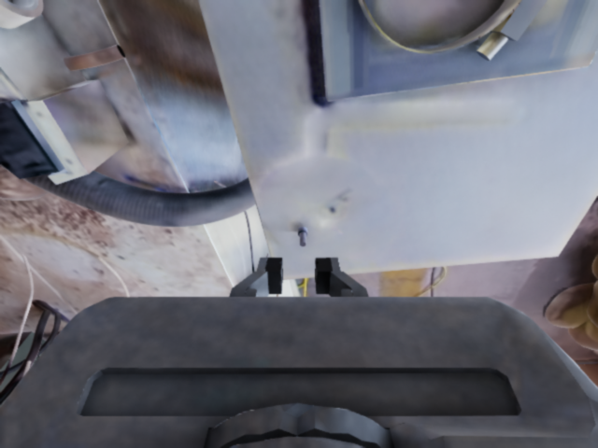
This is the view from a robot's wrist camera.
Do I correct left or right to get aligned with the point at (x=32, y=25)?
Left.
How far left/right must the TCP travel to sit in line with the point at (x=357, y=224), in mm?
Right 48 mm.
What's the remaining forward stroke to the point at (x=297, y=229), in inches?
2 in.
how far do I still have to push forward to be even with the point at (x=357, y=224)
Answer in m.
0.05 m.
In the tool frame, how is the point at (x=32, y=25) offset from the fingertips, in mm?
Left 271 mm; up 161 mm; forward 189 mm.
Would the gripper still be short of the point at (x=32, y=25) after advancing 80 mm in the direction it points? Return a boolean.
True
